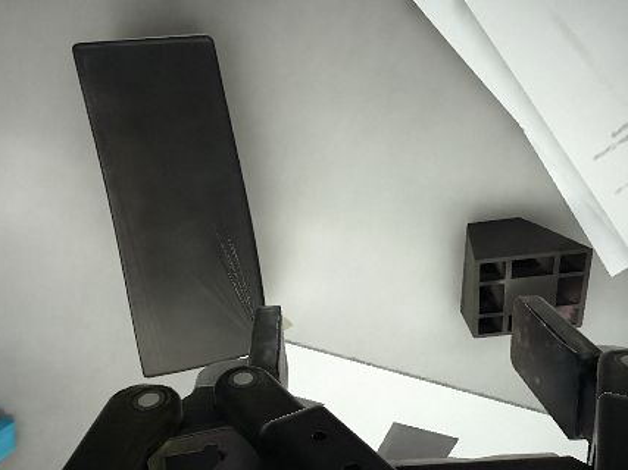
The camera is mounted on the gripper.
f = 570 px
Prompt: What's the distance to the paper sheet at x=494, y=68 from the camera position?
A. 0.232 metres
B. 0.140 metres
C. 0.383 metres
Response: A.

Prompt: Give me the range from the camera to the black box at x=187, y=221.
A. 0.208 metres
B. 0.372 metres
Response: A.

Prompt: Which one is closer up, pixel x=475, y=35 or pixel x=390, y=419?
A. pixel x=475, y=35
B. pixel x=390, y=419
Response: A.

Prompt: Depth reading at pixel x=364, y=228?
A. 0.602 metres
B. 0.399 metres
C. 0.264 metres
Response: C.

